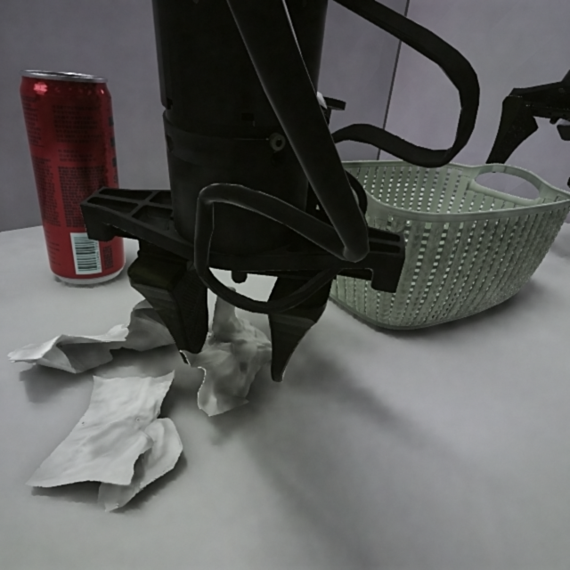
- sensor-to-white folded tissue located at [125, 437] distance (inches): 7.1
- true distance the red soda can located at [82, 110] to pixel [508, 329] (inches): 13.6
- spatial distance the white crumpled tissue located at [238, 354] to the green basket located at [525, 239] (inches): 8.9
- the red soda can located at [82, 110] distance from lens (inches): 10.7
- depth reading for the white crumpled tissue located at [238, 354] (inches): 9.6
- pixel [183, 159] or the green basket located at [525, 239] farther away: green basket located at [525, 239]
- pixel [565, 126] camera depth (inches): 19.2
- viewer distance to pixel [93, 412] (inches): 8.1
